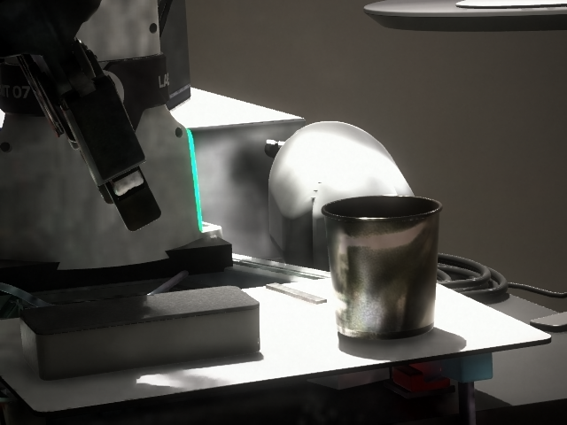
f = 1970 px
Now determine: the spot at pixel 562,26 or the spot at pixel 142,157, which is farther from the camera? the spot at pixel 562,26
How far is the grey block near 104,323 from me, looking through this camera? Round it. about 106 centimeters
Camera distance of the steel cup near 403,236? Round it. about 109 centimeters
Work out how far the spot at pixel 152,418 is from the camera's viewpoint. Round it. about 118 centimeters
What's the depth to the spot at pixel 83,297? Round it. about 143 centimeters
